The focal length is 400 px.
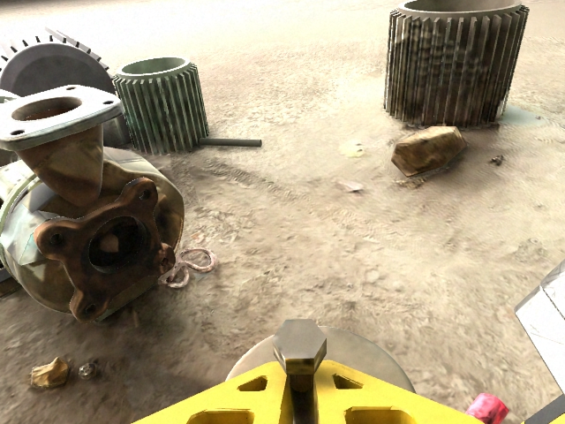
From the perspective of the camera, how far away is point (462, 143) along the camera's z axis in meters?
1.03

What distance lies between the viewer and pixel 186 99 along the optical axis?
3.595 ft

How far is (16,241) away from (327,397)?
1.741 feet

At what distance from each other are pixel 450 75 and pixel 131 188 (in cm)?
91.4

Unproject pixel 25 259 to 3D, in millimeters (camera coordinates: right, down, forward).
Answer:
(-304, 56, 472)

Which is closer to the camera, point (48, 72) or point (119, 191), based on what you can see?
point (119, 191)

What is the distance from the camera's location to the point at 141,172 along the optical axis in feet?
1.93

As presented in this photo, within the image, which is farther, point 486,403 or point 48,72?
point 48,72

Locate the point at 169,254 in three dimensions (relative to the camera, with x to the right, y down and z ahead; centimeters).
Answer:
(-17.7, 6.7, 62.3)

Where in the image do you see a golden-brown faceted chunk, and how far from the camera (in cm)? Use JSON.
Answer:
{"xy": [414, 159], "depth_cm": 94.8}

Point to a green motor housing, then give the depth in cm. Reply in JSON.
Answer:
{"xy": [174, 109], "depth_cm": 108.0}

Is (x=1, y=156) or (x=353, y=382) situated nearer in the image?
(x=353, y=382)

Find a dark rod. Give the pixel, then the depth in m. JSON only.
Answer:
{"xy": [251, 142], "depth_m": 1.128}

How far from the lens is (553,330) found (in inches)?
4.28

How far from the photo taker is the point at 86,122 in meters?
0.44

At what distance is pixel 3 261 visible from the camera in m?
0.57

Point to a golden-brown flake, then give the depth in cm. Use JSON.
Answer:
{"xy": [58, 371], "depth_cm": 54.6}

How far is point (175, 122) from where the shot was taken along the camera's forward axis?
1.11 m

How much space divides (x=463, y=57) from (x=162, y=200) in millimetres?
875

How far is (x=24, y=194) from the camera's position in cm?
54.6

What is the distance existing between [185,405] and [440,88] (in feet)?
3.85
